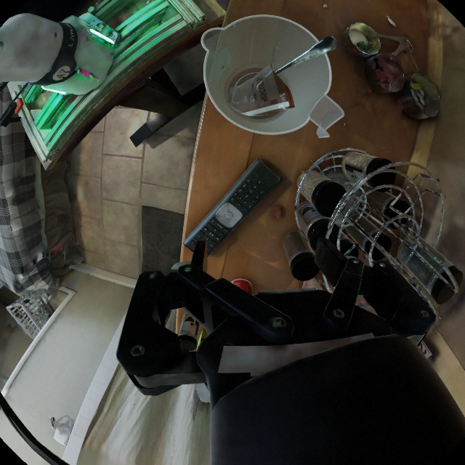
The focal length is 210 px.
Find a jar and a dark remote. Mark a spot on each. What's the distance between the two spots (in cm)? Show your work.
Jar: pixel (353, 167), depth ~ 26.1 cm
Dark remote: pixel (234, 209), depth ~ 32.6 cm
Gap in the image plane ~ 17.9 cm
Depth gap = 32.6 - 26.1 = 6.5 cm
Distance = sqrt(gap in the image plane**2 + depth gap**2) = sqrt(17.9**2 + 6.5**2) = 19.0 cm
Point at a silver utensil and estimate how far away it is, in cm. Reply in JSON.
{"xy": [332, 43], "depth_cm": 13.1}
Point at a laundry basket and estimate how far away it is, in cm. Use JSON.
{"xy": [23, 304], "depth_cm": 104.6}
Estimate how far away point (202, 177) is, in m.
0.33
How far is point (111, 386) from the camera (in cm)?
66.8
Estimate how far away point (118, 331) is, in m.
1.10
